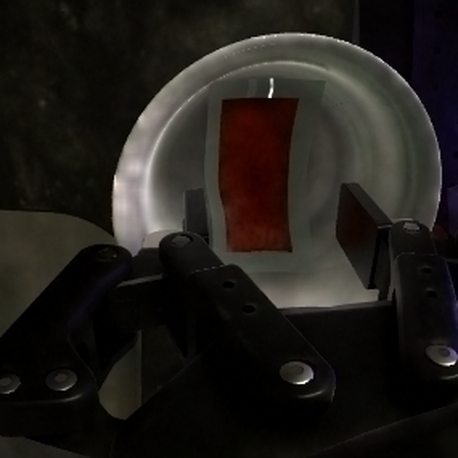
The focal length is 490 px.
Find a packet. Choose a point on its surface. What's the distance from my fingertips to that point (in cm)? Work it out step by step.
Where the fingertips would meet: pixel (271, 208), depth ≈ 17.0 cm
Packet: pixel (253, 222), depth ≈ 20.4 cm
Forward = object depth - fingertip depth = 20.4 - 17.0 = 3.4 cm
Right of the fingertips ≈ -0.1 cm
Down from the fingertips ≈ 0.9 cm
Total distance = sqrt(forward^2 + right^2 + down^2) = sqrt(3.4^2 + (-0.1)^2 + 0.9^2) = 3.5 cm
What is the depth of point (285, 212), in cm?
20.2
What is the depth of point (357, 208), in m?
0.14
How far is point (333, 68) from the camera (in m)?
0.15
